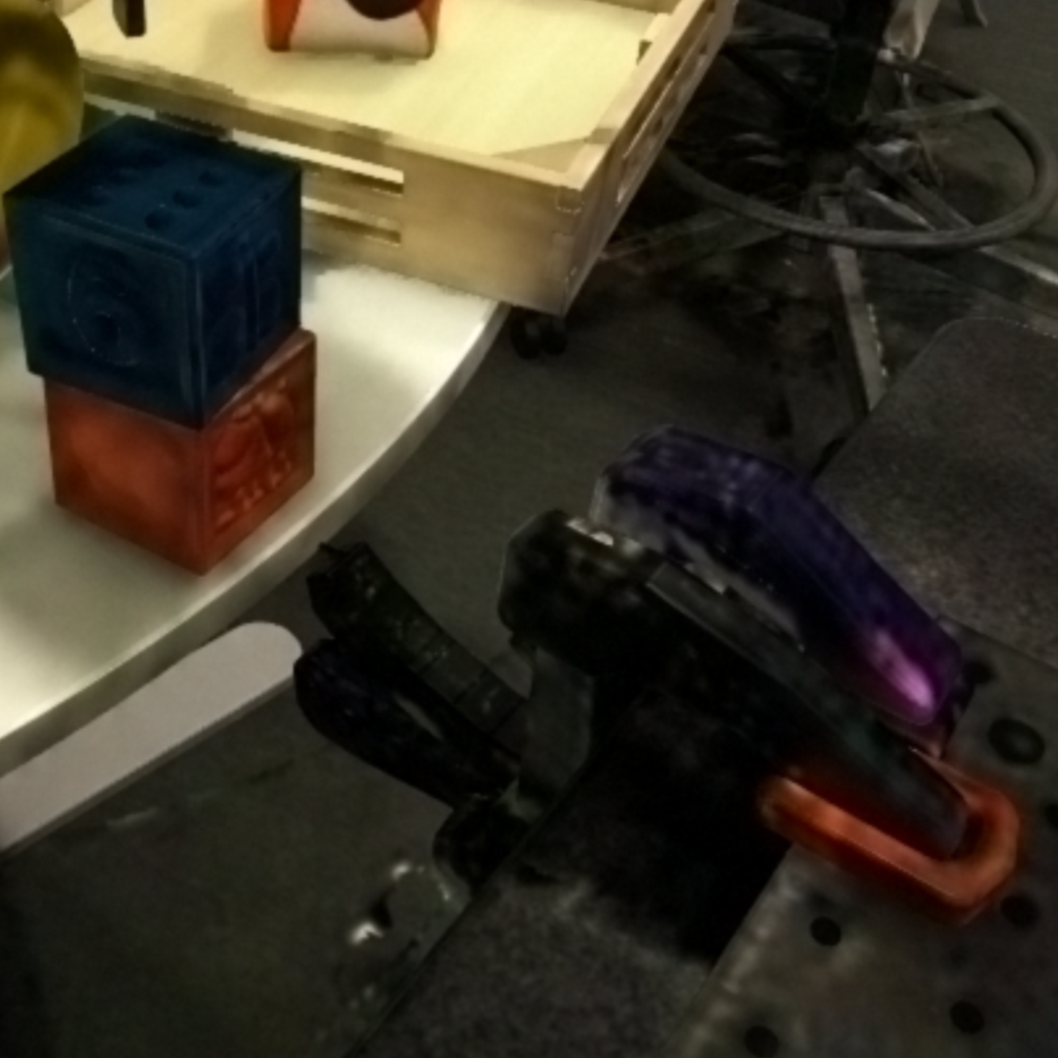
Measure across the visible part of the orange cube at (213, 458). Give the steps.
Physical size ≈ 7.5 cm
Edges: (55, 489), (313, 439)
Size in the image = √((313 − 55)² + (489 − 439)²) = 263 px
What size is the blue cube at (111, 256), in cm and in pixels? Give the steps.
Physical size ≈ 8.5 cm
Edges: (5, 225), (301, 312)
Size in the image = √((301 − 5)² + (312 − 225)²) = 309 px
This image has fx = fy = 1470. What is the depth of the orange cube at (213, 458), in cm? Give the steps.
Depth = focal length × physical size / size in the image = 1470 × 7.5 / 263 = 41.9 cm
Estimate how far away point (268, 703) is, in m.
1.31
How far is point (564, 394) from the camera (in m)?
1.70
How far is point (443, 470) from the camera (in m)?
1.57
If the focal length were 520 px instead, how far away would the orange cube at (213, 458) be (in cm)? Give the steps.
Depth = focal length × physical size / size in the image = 520 × 7.5 / 263 = 14.8 cm
